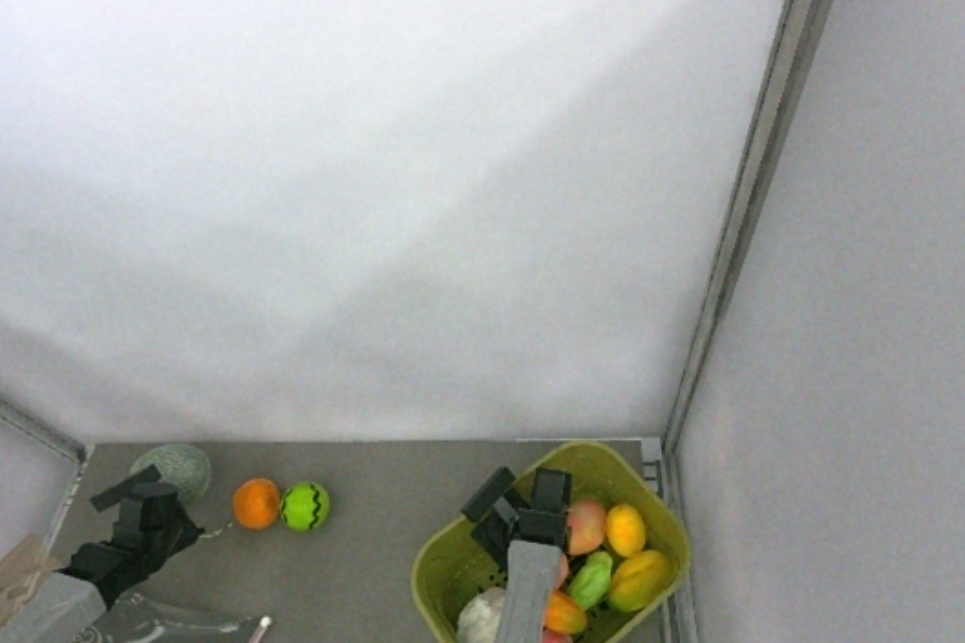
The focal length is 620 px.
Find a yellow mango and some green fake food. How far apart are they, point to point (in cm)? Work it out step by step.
Yellow mango: pixel (622, 536), depth: about 100.3 cm
Green fake food: pixel (300, 514), depth: about 108.2 cm
Difference in the image plane: about 54.7 cm
Depth difference = 108.2 - 100.3 = 7.9 cm
Straight-line distance = sqrt(difference in the image plane^2 + depth difference^2) = sqrt(54.7^2 + 7.9^2) = 55.3 cm
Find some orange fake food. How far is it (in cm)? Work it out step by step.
Location: (254, 512)
Edges: (256, 478), (256, 527)
Apparent size = 527 - 478 = 49 px
Real size: about 8.7 cm
Depth = focal length * real size / apparent size = 620 * 8.7 / 49 = 110.1 cm
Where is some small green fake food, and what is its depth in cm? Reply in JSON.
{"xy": [596, 570], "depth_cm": 98.6}
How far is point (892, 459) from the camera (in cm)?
41.6
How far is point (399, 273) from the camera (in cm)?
81.3
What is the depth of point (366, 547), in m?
1.116
